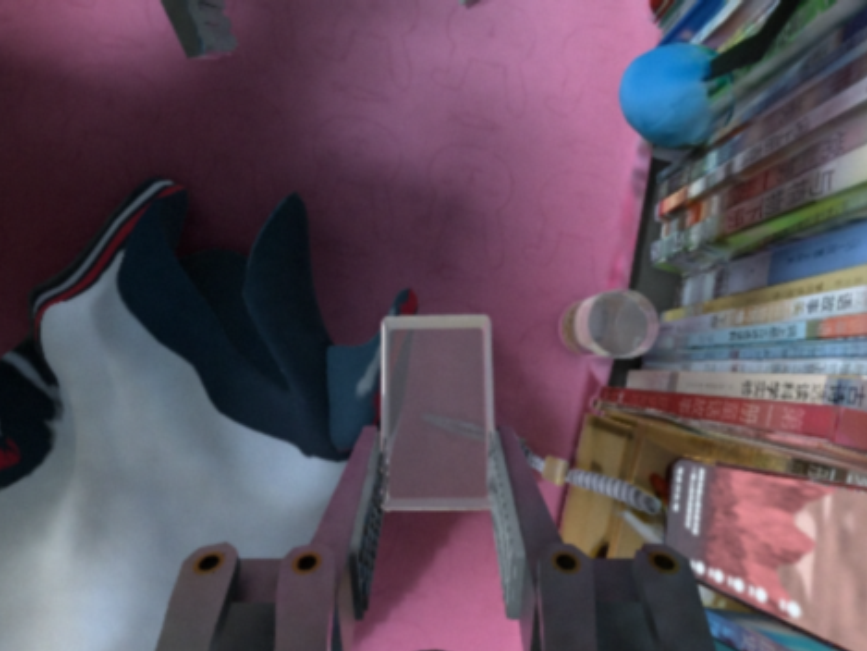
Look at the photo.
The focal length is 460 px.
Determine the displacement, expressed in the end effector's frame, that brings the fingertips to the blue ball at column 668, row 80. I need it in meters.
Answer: 0.160 m to the right, 0.149 m up and 0.236 m forward.
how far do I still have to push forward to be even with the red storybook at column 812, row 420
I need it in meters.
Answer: ~0.041 m.
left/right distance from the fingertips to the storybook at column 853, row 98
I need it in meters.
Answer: 0.217 m to the right.
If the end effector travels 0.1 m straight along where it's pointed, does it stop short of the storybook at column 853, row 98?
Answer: Yes.
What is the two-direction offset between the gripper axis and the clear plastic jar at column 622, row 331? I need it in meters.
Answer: 0.142 m to the right and 0.025 m down.
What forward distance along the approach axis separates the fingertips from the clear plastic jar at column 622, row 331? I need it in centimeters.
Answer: ~20.4 cm.
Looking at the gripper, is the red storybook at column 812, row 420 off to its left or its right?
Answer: Right.
